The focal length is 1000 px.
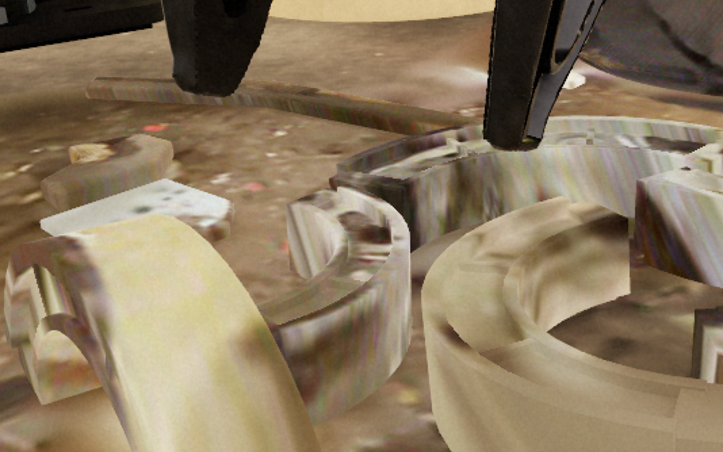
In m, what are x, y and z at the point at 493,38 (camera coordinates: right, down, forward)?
(0.019, -0.027, 0.143)

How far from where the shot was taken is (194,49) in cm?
16.8

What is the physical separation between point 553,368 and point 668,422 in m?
0.031

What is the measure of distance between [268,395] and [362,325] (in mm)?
52

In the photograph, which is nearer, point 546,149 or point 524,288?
point 524,288

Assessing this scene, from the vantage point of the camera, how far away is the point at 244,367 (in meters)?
0.165

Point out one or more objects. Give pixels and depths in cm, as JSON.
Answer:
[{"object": "cream half ring", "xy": [65, 301], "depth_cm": 19.5}, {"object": "beige half ring", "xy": [497, 367], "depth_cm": 17.7}, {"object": "bent brown strip", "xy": [264, 92], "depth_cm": 41.1}]

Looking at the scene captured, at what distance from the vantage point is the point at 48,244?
187 millimetres

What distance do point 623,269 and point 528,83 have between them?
11.7 cm

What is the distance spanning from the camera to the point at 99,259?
17.8 centimetres

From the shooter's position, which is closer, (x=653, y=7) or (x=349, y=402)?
(x=349, y=402)

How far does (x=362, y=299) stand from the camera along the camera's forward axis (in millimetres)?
211

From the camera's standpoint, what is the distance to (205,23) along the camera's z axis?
0.552 feet

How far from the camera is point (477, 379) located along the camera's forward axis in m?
0.177

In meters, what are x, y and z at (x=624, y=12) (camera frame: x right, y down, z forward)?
(0.113, -0.091, 0.430)

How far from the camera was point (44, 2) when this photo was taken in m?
0.531

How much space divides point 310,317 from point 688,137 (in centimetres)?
15.4

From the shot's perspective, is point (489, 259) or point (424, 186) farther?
point (424, 186)
